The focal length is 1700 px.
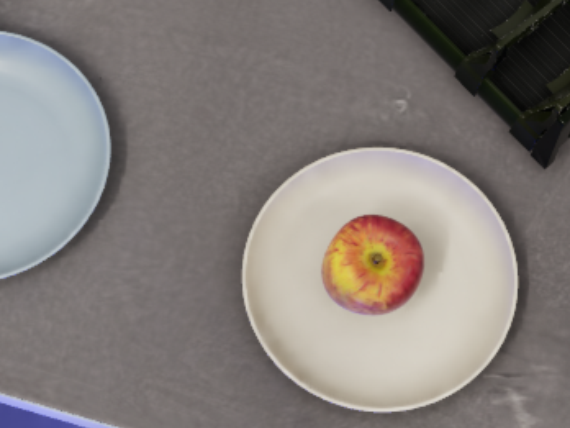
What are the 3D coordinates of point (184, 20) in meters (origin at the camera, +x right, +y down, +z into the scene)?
(-0.077, -0.147, 1.302)

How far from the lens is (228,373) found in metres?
1.203

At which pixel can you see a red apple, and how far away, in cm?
[379, 248], 117.1 cm

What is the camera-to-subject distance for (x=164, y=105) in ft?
4.189

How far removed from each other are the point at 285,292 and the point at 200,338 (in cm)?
6.9

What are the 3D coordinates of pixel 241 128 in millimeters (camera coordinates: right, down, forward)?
(-32, -63, 1271)

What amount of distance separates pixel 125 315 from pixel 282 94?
207 millimetres

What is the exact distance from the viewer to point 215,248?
4.057ft

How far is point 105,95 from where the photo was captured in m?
1.279

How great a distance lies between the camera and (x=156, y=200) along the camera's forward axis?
4.099 feet

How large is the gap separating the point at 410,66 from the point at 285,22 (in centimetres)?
10.1

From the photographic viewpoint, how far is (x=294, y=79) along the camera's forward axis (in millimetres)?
1285

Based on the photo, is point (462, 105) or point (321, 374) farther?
point (462, 105)

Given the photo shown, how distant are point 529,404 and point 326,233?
0.629 feet

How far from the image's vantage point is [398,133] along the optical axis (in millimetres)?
1270

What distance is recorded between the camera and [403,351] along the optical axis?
3.954 ft
